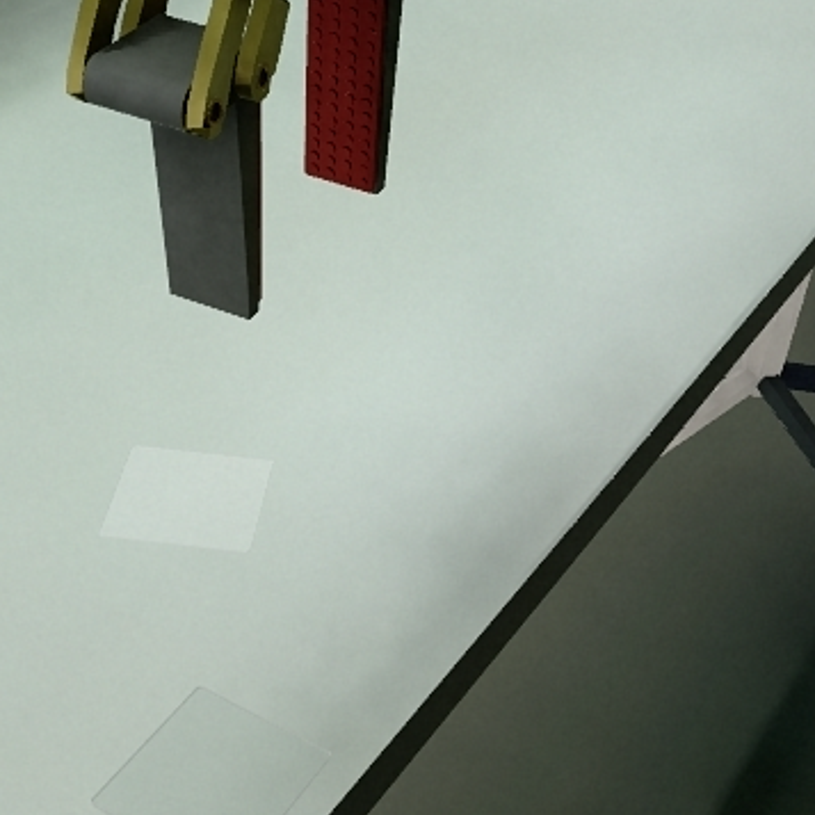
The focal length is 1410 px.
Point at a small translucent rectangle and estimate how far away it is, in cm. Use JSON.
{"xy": [224, 496], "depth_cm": 49.0}
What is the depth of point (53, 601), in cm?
45.0
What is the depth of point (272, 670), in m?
0.435
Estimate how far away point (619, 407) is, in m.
0.544
